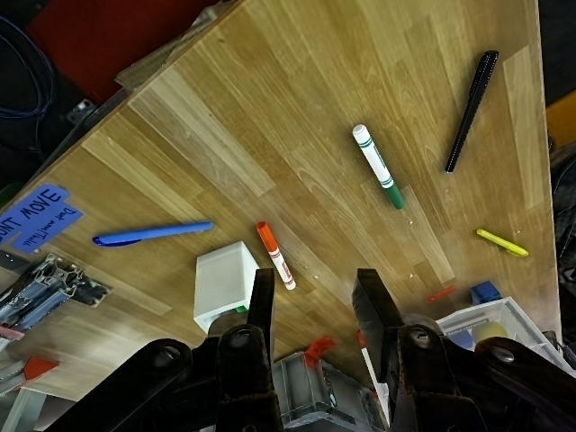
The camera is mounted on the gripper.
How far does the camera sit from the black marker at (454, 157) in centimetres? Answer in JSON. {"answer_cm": 38.0}
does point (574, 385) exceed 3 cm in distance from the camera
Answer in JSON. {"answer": true}
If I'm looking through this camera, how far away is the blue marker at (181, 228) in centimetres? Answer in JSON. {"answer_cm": 37.8}
